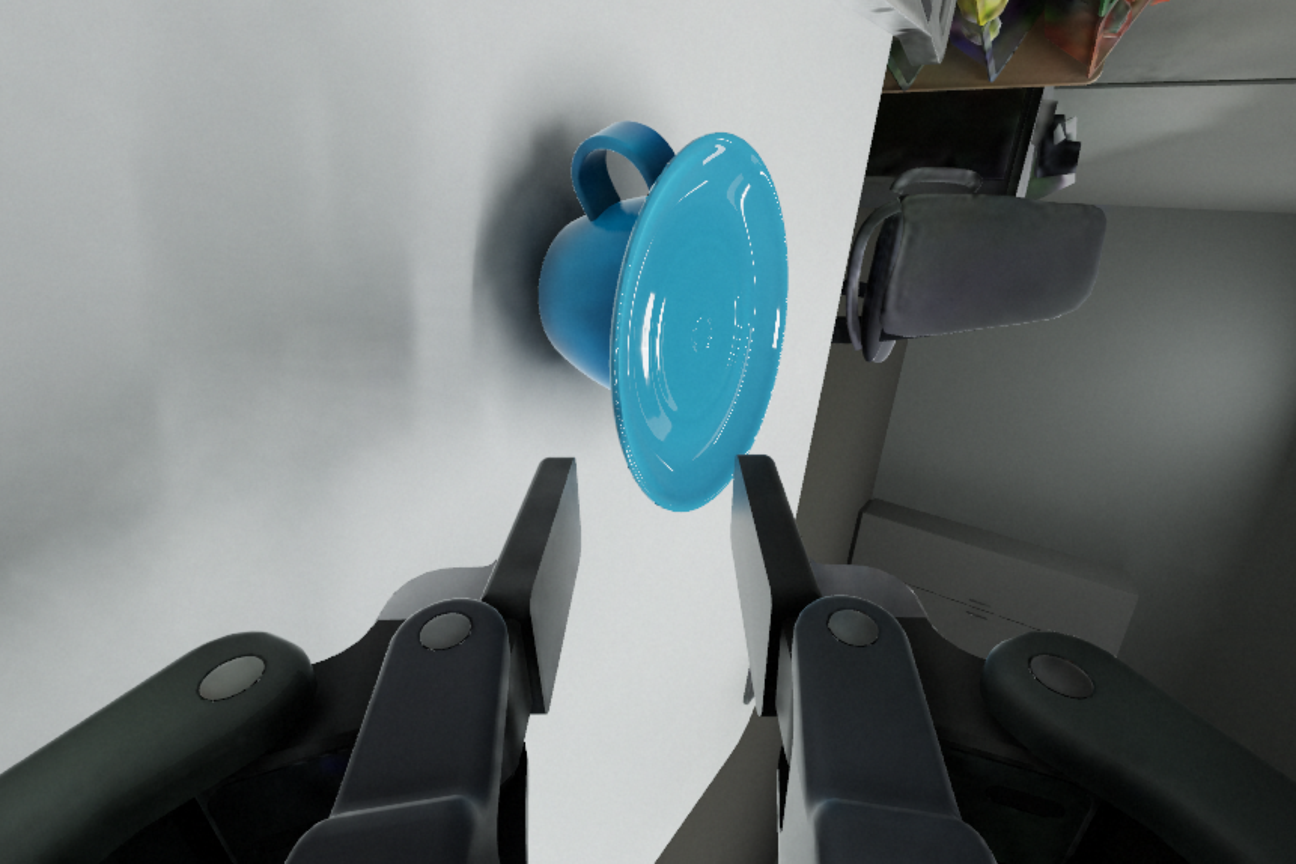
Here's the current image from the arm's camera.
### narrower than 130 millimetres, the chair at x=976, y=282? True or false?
false

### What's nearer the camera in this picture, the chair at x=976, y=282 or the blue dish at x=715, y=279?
the blue dish

